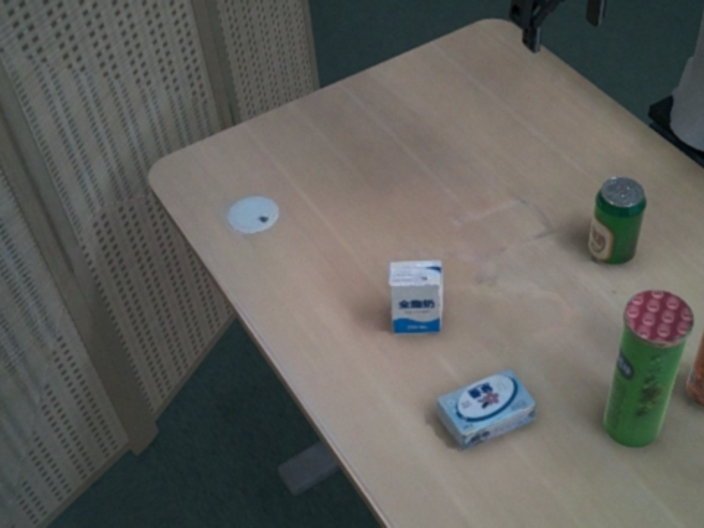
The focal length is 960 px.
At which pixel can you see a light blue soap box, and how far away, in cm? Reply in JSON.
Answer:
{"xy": [503, 407], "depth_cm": 112.8}

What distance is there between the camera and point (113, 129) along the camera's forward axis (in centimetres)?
162.8

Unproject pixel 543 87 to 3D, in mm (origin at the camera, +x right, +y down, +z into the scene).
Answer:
(315, -291, 1570)

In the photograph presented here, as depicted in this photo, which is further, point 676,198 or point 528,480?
point 676,198

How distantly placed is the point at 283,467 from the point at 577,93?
94.9 cm

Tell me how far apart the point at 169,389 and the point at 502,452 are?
3.598 feet

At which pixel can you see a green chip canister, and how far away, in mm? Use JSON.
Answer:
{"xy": [634, 376], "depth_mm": 1019}

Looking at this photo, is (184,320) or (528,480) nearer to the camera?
(528,480)

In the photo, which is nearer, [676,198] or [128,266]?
[676,198]

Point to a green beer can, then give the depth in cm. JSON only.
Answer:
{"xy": [625, 228], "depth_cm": 124.1}

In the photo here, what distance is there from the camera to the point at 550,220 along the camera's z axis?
4.491 feet

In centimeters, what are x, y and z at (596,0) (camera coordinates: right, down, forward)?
(29.1, -31.4, 113.4)

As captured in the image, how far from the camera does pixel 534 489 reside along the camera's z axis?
1092 millimetres

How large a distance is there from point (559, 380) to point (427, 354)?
17.0 cm

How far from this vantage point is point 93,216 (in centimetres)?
165.5

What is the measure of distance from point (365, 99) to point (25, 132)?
53.1 cm

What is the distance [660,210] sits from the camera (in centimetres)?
136.5

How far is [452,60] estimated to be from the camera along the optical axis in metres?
1.64

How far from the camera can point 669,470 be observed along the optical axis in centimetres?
109.3

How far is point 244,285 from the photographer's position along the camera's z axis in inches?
52.55
